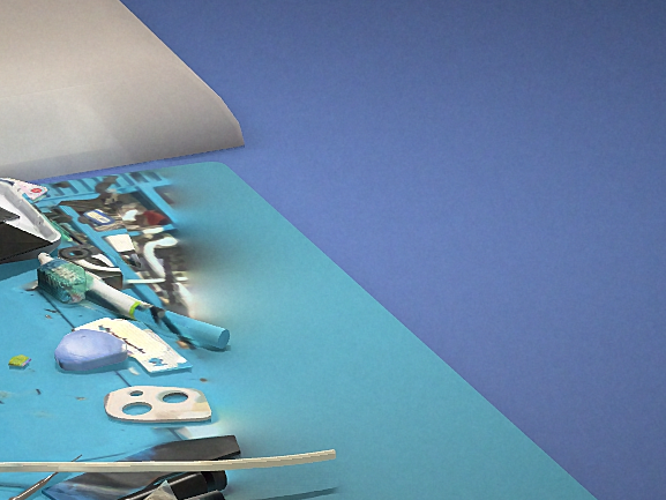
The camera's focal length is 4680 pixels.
Tell me which of the surface at column 271, row 437 and the surface at column 156, row 49 is more distant from the lens.
the surface at column 156, row 49
Does the surface at column 58, row 105 lie farther from the camera than the surface at column 207, row 442?
yep
How far off is the toothbrush near column 73, row 283 from whoever took this picture?
about 190 centimetres
What's the camera's distance to the surface at column 206, row 207?
about 200 centimetres
Estimate the real-world distance between the surface at column 58, row 105 and the toothbrush near column 73, row 283.
about 16 centimetres
